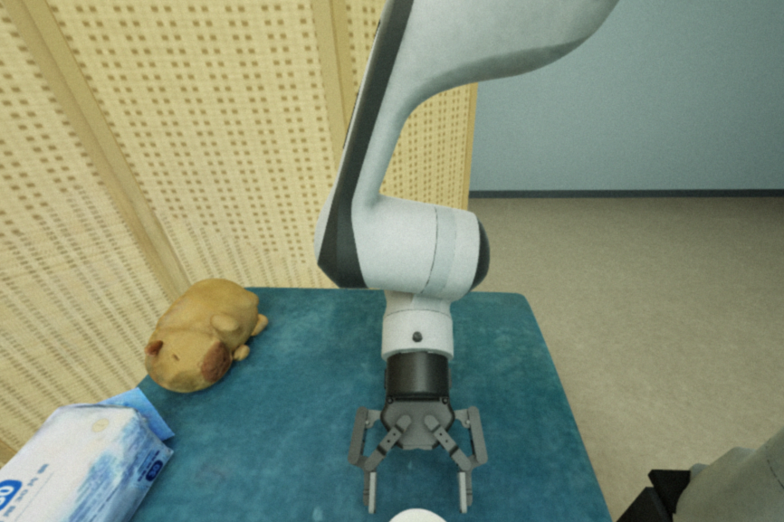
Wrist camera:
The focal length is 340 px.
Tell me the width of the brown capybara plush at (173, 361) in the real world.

12.7 cm

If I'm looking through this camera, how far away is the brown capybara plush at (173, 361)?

48.4 cm

